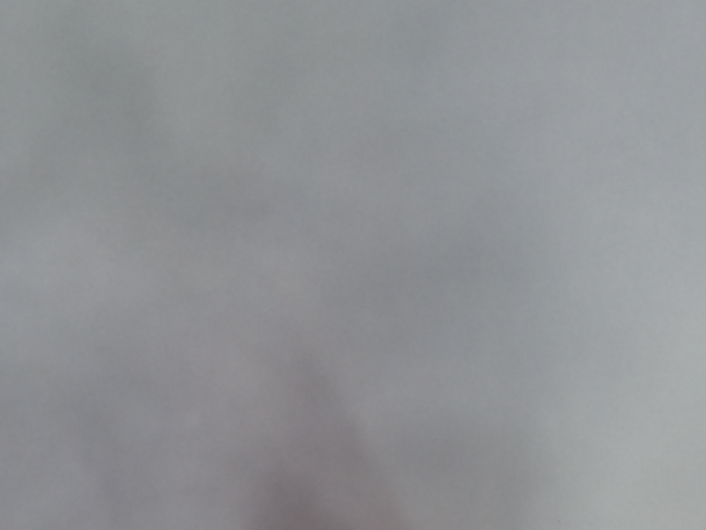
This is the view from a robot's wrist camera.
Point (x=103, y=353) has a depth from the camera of 21.0 cm.
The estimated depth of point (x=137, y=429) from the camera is 21.1 cm.
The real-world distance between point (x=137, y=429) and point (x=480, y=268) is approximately 8.2 cm.
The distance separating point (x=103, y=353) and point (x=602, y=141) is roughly 11.7 cm.
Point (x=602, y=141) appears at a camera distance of 21.1 cm.
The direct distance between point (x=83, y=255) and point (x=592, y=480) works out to 12.1 cm.
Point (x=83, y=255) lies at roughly 20.8 cm from the camera.
